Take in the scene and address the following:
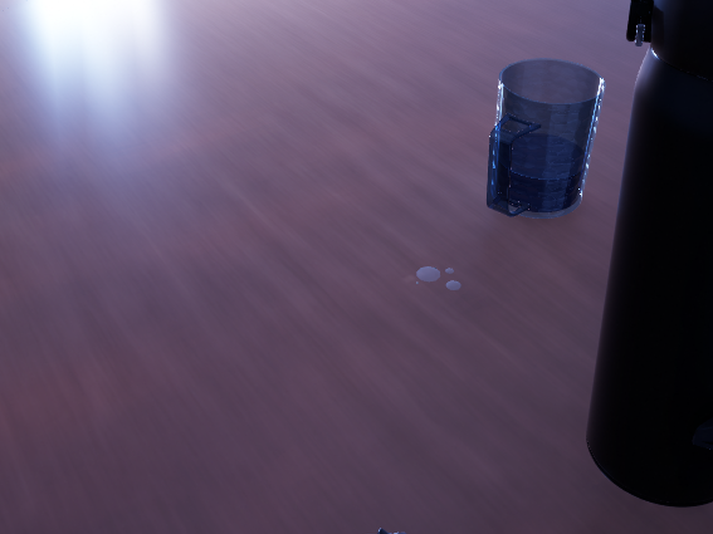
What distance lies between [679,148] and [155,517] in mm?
302

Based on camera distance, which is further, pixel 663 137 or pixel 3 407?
pixel 3 407

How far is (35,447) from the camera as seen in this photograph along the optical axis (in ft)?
1.424

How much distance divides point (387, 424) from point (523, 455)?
7.6 cm

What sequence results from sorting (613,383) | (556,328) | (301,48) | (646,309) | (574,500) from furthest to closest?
(301,48), (556,328), (574,500), (613,383), (646,309)

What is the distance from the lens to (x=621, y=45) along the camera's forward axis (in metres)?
0.841

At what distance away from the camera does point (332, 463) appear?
0.420 m

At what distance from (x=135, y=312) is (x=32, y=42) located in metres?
0.482

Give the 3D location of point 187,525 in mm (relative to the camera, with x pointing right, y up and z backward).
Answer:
(-82, -127, -393)

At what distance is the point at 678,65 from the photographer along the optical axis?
0.739 ft

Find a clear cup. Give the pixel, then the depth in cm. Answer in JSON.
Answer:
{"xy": [556, 106], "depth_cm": 52.7}

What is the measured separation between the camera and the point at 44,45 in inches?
33.60

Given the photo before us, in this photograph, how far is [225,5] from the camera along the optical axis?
37.10 inches

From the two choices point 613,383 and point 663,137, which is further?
point 613,383

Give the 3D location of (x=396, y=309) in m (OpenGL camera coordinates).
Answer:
(0.026, -0.028, -0.513)

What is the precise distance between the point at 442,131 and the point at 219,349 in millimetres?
314

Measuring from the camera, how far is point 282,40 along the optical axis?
0.859 m

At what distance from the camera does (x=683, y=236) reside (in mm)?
245
